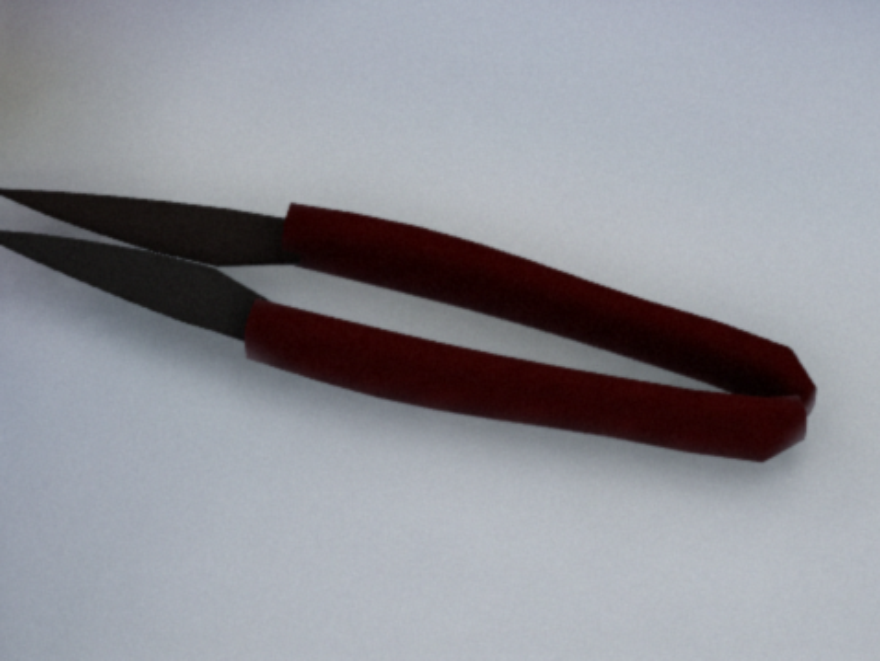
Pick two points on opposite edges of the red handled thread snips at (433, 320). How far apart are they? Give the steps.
Physical size: about 9.1 cm
Edges: (129, 244), (809, 414)
Apparent size = sqrt((809 - 129)^2 + (414 - 244)^2) = 701 px
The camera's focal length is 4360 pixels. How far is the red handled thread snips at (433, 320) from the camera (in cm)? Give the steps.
Depth = focal length * physical size / apparent size = 4360 * 9.1 / 701 = 56.6 cm
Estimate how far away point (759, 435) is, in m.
0.543
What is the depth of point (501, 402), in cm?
54.7
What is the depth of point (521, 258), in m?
0.553
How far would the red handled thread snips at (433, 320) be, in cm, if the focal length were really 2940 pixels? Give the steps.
Depth = focal length * physical size / apparent size = 2940 * 9.1 / 701 = 38.2 cm
